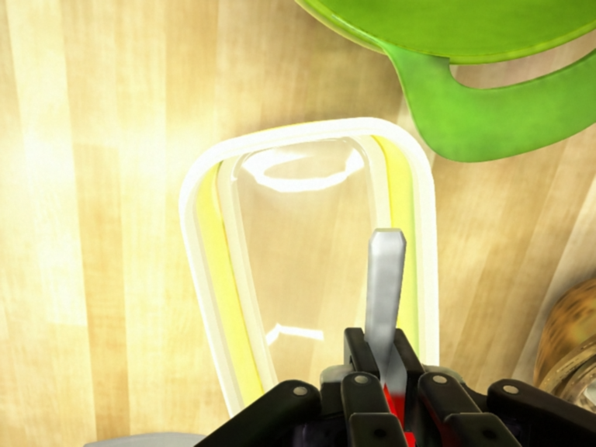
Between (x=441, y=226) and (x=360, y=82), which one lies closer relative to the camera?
(x=360, y=82)

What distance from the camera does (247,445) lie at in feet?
0.31

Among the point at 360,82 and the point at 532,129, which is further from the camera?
the point at 360,82

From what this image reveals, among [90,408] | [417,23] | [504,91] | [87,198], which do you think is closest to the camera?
[504,91]

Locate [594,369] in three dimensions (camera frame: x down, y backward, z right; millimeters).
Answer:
(78, -217, 157)

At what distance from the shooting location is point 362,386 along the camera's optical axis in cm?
11.8

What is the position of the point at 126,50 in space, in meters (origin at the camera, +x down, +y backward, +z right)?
(-0.091, -0.215, -0.090)

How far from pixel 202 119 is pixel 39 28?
3.59 inches

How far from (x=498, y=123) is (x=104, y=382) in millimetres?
306

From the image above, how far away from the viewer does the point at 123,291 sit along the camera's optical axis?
27.1cm

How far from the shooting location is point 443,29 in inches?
7.26

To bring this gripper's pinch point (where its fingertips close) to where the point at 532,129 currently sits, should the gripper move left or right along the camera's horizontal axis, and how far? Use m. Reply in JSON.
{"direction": "right", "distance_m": 0.061}

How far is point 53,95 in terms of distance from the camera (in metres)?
0.22

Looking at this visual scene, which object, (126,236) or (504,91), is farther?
(126,236)

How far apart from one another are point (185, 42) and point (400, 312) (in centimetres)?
20.5

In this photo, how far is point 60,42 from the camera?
8.34 inches

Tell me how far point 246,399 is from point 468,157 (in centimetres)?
19.1

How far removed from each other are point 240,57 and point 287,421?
0.18 m

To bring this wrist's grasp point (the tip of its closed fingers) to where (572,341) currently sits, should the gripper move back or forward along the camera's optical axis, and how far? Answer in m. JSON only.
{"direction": "forward", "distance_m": 0.064}

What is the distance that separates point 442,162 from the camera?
24.7cm

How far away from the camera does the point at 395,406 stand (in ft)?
0.48

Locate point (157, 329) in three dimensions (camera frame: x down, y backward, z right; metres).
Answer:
(0.074, -0.285, -0.098)

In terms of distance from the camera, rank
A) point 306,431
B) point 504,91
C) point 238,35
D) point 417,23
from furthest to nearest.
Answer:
point 238,35
point 417,23
point 504,91
point 306,431

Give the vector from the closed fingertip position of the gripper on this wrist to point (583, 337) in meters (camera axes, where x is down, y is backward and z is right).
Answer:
(0.011, -0.058, 0.127)

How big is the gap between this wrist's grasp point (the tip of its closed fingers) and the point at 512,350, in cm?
19.5

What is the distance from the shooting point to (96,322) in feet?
0.92

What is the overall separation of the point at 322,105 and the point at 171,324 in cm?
17.9
